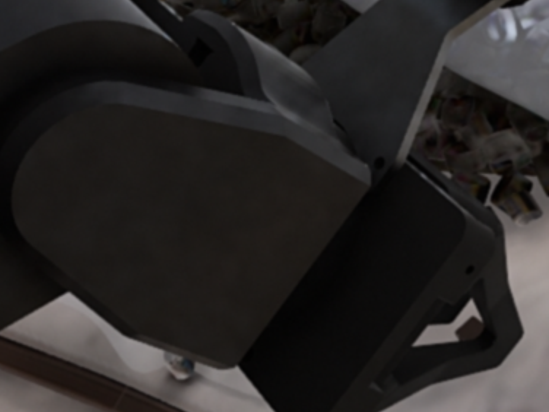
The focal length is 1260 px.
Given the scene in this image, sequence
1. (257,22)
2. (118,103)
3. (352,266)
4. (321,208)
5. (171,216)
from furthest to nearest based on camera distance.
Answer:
1. (257,22)
2. (352,266)
3. (321,208)
4. (171,216)
5. (118,103)

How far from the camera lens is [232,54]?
0.272 m

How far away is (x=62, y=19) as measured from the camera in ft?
0.745

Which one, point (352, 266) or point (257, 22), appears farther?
point (257, 22)

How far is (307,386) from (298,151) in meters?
0.064

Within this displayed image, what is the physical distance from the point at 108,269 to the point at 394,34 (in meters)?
0.102

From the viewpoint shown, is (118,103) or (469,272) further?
(469,272)

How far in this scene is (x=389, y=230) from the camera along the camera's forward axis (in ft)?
0.959

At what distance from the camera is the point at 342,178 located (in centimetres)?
26.8

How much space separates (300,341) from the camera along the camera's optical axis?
299 mm

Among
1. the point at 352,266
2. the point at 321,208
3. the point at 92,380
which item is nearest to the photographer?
the point at 321,208

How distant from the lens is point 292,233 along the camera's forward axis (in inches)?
10.58

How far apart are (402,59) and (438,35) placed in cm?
1.1

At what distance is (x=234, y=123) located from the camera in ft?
0.805

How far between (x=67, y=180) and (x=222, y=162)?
3.2 cm

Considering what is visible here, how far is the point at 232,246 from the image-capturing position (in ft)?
0.859

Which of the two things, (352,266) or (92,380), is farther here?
(92,380)

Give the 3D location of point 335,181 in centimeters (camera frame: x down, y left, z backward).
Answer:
(-0.5, -1.3, -26.7)

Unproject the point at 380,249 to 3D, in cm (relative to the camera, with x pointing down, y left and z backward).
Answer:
(1.0, -2.5, -29.2)

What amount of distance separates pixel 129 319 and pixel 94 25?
6.3cm

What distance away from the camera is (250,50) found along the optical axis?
0.273m

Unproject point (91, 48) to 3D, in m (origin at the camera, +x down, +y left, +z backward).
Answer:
(-0.029, 0.033, -0.231)

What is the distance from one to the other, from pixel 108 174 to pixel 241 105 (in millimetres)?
31
